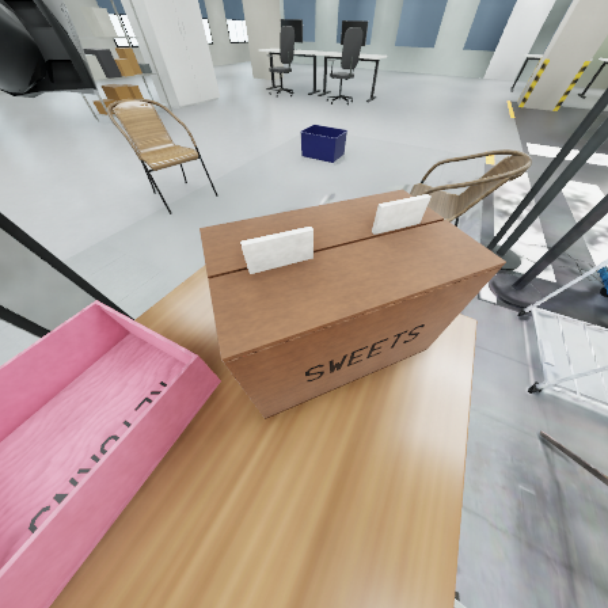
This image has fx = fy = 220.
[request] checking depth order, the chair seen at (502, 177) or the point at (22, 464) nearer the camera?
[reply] point at (22, 464)
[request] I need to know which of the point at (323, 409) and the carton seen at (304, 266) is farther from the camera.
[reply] point at (323, 409)
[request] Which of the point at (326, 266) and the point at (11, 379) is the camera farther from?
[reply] point at (11, 379)
